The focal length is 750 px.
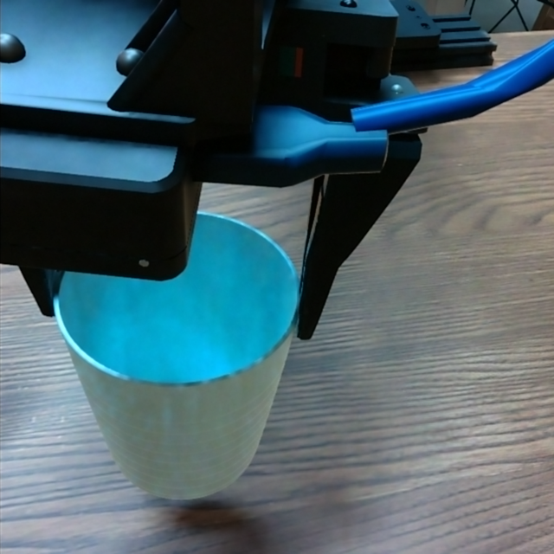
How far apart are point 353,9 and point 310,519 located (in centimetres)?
21.6

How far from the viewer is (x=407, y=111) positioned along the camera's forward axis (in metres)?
0.13

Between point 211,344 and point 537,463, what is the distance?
0.16 m

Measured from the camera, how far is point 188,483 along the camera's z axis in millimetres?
258

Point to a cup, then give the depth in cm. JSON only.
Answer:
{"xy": [184, 416], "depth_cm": 22.1}

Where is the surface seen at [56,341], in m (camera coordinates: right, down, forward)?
(-0.111, 0.033, 0.380)

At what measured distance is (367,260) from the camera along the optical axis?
0.44 metres

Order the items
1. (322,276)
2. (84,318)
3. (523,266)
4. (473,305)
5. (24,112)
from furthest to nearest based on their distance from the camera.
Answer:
(523,266), (473,305), (84,318), (322,276), (24,112)

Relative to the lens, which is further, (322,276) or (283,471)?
(283,471)

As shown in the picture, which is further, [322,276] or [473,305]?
[473,305]

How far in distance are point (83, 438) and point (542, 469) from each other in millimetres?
206

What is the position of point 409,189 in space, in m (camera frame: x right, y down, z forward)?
(0.087, -0.057, 0.492)

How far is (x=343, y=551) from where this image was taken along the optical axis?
30.3 cm

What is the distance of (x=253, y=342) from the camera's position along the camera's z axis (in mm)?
282

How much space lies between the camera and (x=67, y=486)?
0.32 metres

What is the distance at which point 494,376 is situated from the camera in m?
0.38

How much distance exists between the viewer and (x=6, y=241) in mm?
127

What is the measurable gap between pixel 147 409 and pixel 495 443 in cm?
19.1
